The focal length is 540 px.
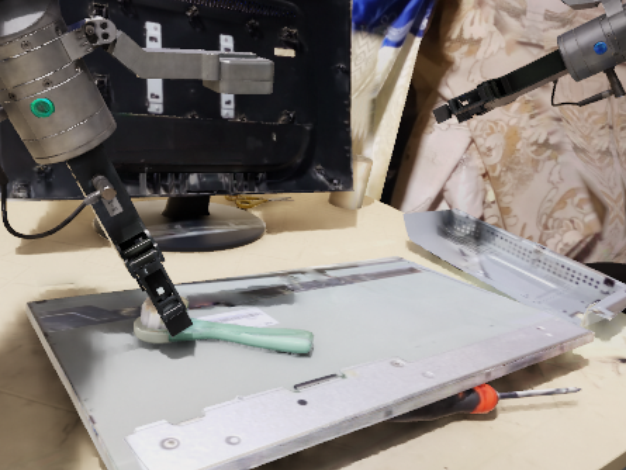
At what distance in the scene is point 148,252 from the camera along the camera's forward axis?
1.189ft

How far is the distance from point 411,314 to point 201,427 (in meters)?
0.27

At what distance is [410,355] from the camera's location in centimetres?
44.7

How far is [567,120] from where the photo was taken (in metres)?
1.33

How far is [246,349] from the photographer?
422 millimetres

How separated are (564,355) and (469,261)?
0.695 feet

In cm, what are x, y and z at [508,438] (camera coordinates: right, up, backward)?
(14.9, -15.5, -42.5)

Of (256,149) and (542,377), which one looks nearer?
(542,377)

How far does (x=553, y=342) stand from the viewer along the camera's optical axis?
19.65 inches

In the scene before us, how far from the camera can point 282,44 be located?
2.495 ft

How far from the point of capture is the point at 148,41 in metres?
0.64

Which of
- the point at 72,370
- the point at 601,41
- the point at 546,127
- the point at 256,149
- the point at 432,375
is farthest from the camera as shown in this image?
the point at 546,127

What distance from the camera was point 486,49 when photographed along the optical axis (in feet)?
4.06

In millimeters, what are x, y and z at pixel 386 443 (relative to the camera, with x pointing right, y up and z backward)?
(52, -148, -392)

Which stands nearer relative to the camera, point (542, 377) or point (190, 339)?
point (190, 339)

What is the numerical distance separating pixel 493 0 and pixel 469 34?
8.4 centimetres

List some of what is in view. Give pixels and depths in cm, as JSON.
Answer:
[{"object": "grey perforated cover", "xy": [543, 291], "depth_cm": 71.5}, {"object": "grey panel", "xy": [196, 391], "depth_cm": 35.5}, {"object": "green handled brush", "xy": [147, 321], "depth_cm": 41.8}]

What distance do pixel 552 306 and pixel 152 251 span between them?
0.52m
